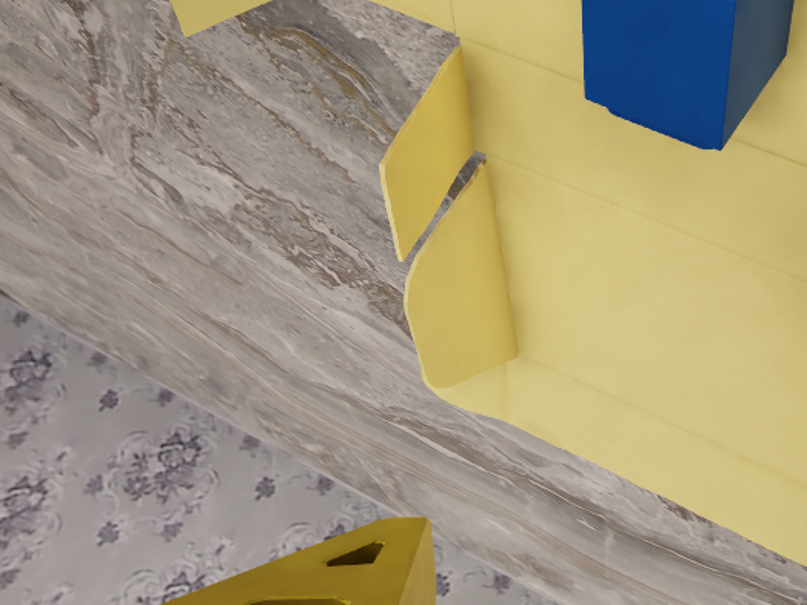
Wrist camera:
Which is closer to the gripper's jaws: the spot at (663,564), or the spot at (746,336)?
The spot at (746,336)
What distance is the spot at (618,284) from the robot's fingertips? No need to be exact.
Approximately 22cm
